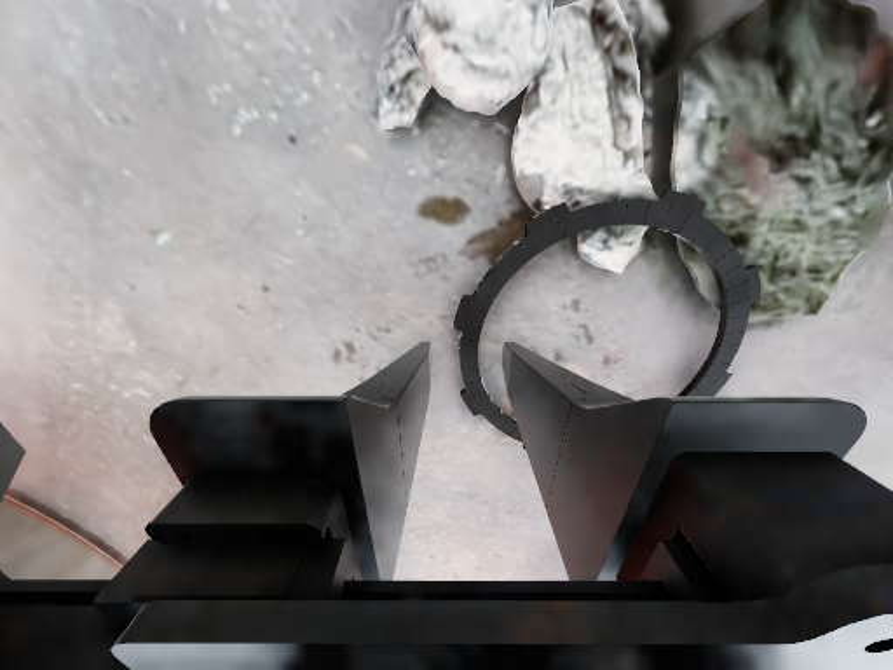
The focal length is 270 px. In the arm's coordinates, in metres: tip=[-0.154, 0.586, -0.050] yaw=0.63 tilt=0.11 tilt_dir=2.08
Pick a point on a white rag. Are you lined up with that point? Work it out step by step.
White rag: at (590, 131)
Spot straight below the gripper: (466, 351)
Error right in the image: about 0.037 m
Error up in the image: about 0.077 m
Image right, in the arm's axes = (cos(yaw), sin(yaw)) = (cos(0.63), sin(0.63)) = (0.808, 0.589)
Image up, in the arm's axes = (-sin(yaw), cos(yaw)) = (-0.589, 0.808)
Move = error right * image right + error up * image up = 0.037 * (0.808, 0.589) + 0.077 * (-0.589, 0.808) = (-0.015, 0.084) m
Target = tip + move = (-0.154, 0.586) + (-0.015, 0.084) = (-0.169, 0.670) m
Length of the move = sqrt((-0.015)^2 + 0.084^2) = 0.085 m
Lined up (within 0.02 m)? 0.085 >= 0.02, so no
